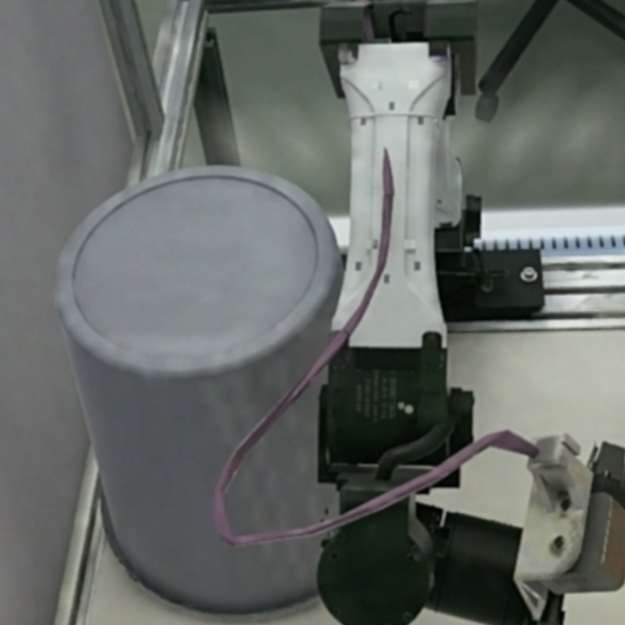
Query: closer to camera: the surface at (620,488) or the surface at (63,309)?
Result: Pretty sure it's the surface at (620,488).
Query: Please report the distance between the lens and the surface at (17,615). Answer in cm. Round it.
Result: 94 cm or so.
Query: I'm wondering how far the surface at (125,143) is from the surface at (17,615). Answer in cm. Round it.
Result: 55 cm
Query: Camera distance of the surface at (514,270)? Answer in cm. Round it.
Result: It's 115 cm away.
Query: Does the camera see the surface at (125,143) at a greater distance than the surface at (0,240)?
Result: Yes
